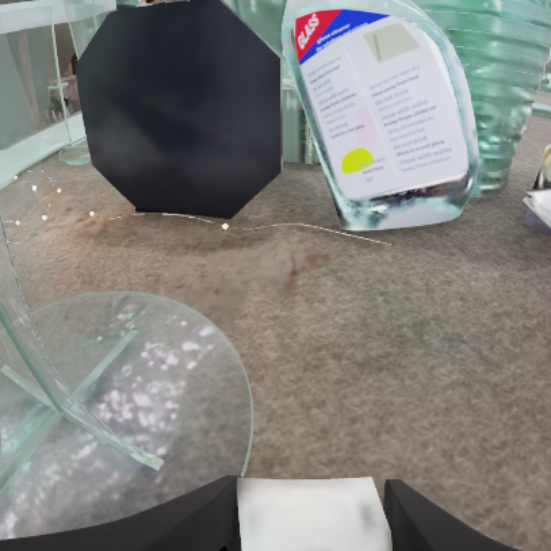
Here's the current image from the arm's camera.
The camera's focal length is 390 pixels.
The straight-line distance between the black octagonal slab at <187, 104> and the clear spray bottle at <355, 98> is 10.1 cm.
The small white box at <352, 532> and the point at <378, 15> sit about 21.9 cm from each other.
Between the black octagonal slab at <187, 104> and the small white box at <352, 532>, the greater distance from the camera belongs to the black octagonal slab.
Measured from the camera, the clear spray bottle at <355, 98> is 20.3 cm away.
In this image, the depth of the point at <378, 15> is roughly 17.0 cm.
